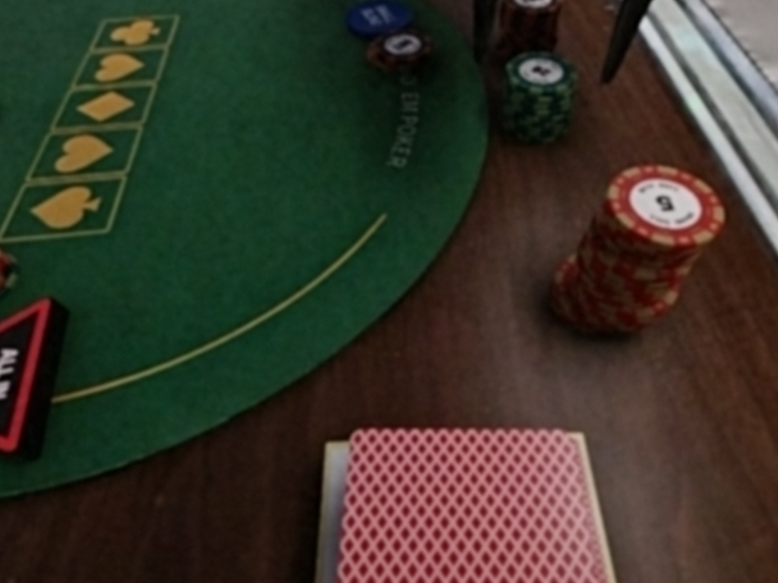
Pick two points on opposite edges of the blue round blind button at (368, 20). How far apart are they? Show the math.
Actual span ≈ 4.9 cm
Opposite edges: (347, 28), (407, 8)
Span in the image = √((407 − 347)² + (28 − 8)²) = 63 px
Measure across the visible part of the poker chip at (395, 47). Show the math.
Actual span ≈ 4.0 cm
Opposite edges: (373, 47), (432, 47)
Span in the image = 432 − 373 = 59 px
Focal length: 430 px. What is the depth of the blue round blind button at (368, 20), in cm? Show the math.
Depth = focal length × actual span ÷ span in the image = 430 × 4.9 ÷ 63 = 33.4 cm
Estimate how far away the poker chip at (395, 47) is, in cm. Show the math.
Depth = focal length × actual span ÷ span in the image = 430 × 4.0 ÷ 59 = 29.2 cm
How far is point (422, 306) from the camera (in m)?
0.20
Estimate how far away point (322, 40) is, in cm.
31.2
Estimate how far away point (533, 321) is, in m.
0.20
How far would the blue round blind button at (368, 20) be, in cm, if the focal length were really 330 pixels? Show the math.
Depth = focal length × actual span ÷ span in the image = 330 × 4.9 ÷ 63 = 25.7 cm
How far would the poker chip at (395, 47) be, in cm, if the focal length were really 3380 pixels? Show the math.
Depth = focal length × actual span ÷ span in the image = 3380 × 4.0 ÷ 59 = 229.2 cm
